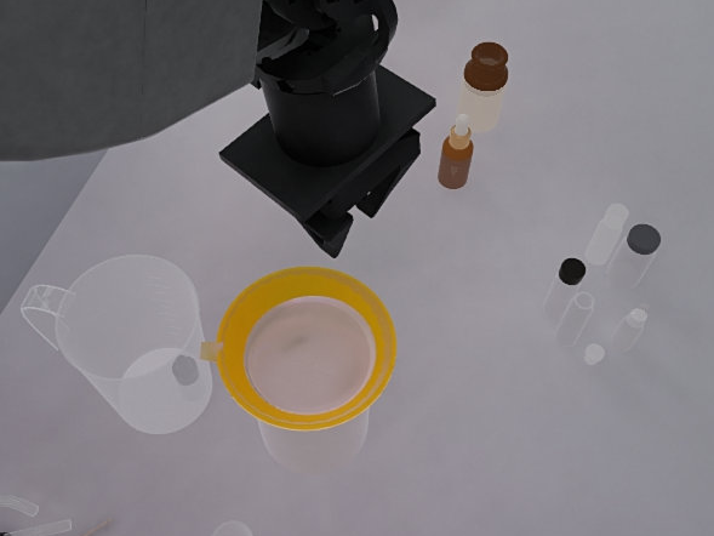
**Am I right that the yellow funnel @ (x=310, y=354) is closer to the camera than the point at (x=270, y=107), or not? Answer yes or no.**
no

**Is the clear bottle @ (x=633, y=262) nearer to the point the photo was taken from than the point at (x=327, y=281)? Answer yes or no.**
no

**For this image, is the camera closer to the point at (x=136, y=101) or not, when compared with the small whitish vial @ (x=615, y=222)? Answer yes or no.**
yes

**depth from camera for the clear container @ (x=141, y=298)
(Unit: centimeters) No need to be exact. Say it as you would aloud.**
sixty centimetres

